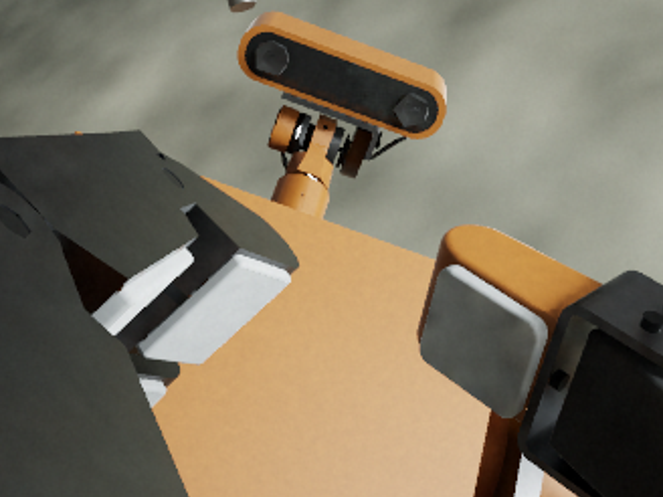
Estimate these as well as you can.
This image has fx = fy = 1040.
The scene depth at the spot at column 542, row 63 is 1.422 m.
From where the picture was taken, the spot at column 288, row 326 is about 0.616 m away.
Along the camera's viewing axis, the spot at column 621, row 366 is 0.173 m out.
A string stretched from the spot at column 91, row 174 to the spot at column 542, row 63 would measure 1.340 m.
Between the spot at column 91, row 174 and the spot at column 144, row 461, the greater distance from the camera belongs to the spot at column 91, row 174.
Measured from the camera, the spot at column 162, row 211 is 0.159 m away.
As far as I can tell, the spot at column 201, row 138 is 1.740 m from the camera.
